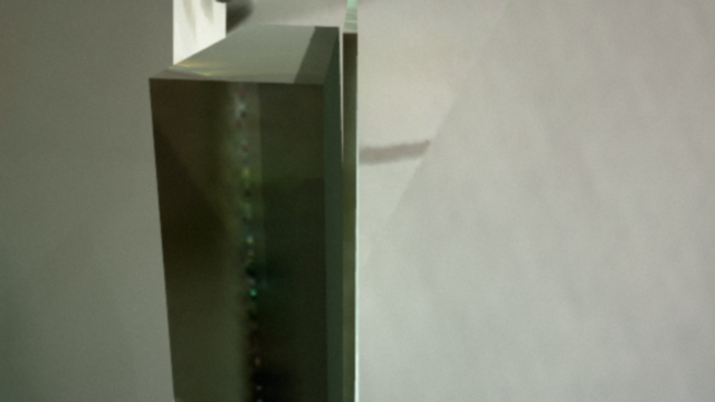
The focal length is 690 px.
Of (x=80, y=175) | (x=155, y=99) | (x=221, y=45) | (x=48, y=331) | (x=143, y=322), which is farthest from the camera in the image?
(x=143, y=322)

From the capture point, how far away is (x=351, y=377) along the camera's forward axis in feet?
0.301

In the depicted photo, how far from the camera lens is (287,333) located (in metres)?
0.101

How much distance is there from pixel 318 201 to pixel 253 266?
14mm

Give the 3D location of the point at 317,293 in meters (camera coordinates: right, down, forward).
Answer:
(-0.006, 0.013, 0.099)

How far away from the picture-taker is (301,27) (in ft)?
0.556

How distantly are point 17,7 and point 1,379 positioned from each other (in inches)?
3.37

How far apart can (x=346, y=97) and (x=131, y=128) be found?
185mm

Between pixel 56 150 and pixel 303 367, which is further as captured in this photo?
pixel 56 150

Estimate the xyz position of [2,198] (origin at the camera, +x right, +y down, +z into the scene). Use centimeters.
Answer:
(-8.0, -0.1, 15.5)

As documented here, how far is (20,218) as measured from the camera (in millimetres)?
163

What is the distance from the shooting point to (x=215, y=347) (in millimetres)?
102

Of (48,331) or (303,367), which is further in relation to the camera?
(48,331)

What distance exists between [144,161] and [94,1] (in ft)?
0.222

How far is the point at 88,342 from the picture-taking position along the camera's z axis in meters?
0.205

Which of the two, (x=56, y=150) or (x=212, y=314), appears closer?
(x=212, y=314)

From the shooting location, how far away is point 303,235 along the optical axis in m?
0.095

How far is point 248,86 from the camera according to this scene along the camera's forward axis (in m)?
0.087

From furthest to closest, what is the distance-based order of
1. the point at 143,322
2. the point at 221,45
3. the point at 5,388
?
the point at 143,322 → the point at 5,388 → the point at 221,45

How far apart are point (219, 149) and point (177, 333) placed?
0.097 ft

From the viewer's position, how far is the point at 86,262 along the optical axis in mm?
203

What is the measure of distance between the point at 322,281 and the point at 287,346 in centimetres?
1.2

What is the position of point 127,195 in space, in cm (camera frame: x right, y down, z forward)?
(-8.0, -0.2, 24.0)
